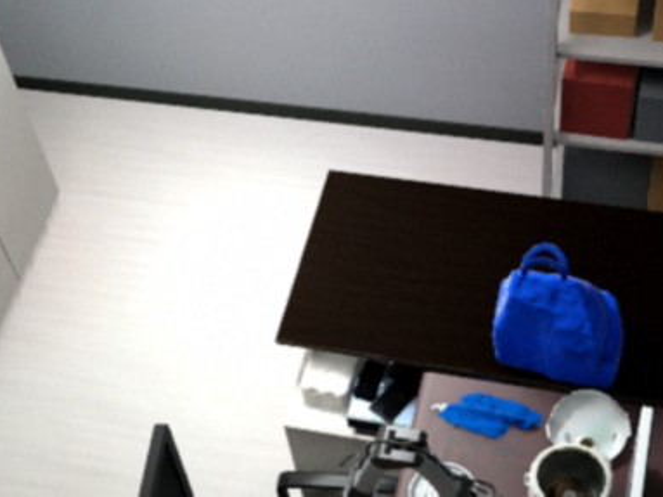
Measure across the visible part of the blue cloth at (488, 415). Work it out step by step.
Physical size ≈ 25.7 cm
Edge pixels: (442, 403), (532, 427)
Size in pixels = √((532 − 442)² + (427 − 403)²) = 93 px
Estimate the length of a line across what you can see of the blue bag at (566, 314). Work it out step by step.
Physical size ≈ 33.8 cm
Edge pixels: (498, 299), (621, 327)
Size in pixels = √((621 − 498)² + (327 − 299)²) = 126 px
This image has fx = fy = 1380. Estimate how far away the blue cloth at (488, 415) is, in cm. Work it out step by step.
Depth = focal length × physical size / size in pixels = 1380 × 25.7 / 93 = 381.4 cm
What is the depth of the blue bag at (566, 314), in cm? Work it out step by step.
Depth = focal length × physical size / size in pixels = 1380 × 33.8 / 126 = 370.2 cm
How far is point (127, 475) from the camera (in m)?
4.76
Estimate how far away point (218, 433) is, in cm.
481.0
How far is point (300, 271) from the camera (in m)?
4.23
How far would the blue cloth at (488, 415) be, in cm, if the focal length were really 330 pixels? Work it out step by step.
Depth = focal length × physical size / size in pixels = 330 × 25.7 / 93 = 91.2 cm
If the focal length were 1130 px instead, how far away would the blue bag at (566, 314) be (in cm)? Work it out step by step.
Depth = focal length × physical size / size in pixels = 1130 × 33.8 / 126 = 303.1 cm
